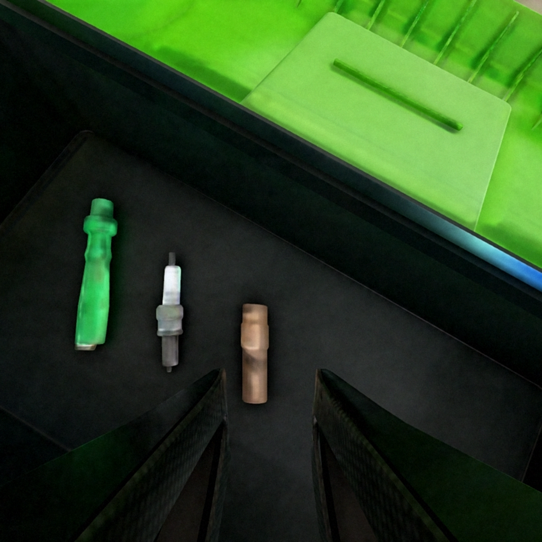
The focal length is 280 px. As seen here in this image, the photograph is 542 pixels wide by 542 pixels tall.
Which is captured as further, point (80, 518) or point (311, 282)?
point (311, 282)

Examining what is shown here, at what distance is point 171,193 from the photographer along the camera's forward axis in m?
0.194

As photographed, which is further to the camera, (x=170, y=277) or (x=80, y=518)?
(x=170, y=277)

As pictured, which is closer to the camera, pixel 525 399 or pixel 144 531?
pixel 144 531

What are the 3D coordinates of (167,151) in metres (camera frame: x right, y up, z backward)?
(-0.061, 0.070, -0.166)

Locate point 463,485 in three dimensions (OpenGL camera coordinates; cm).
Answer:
(2.0, -2.2, -2.9)

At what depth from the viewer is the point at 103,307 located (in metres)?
0.167

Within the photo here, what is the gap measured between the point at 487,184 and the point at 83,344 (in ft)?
0.815

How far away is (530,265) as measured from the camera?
3.78 inches

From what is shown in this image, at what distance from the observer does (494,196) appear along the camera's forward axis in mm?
191

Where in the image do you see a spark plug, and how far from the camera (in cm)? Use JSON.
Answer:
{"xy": [170, 352], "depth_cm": 16.6}

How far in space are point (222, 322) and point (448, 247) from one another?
0.128 meters

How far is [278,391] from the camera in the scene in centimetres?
17.2

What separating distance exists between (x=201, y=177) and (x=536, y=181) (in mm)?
233

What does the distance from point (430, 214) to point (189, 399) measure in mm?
95

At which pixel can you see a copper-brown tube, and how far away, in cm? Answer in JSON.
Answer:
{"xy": [252, 314], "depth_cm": 16.5}

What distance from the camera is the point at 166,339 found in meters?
0.167

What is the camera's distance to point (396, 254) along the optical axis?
13.4 centimetres

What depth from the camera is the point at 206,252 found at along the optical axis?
18.7 cm
